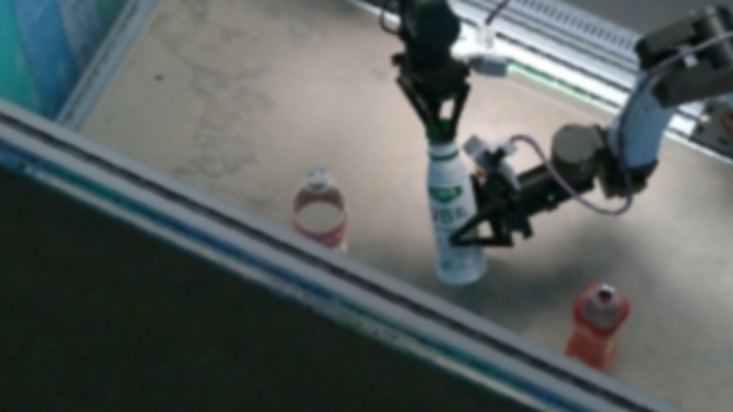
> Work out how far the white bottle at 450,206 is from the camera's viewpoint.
The white bottle at 450,206 sits about 2.83 m away.
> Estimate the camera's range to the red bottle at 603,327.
2.77 m or so.
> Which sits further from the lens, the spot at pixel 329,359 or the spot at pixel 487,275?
The spot at pixel 487,275 is deeper.
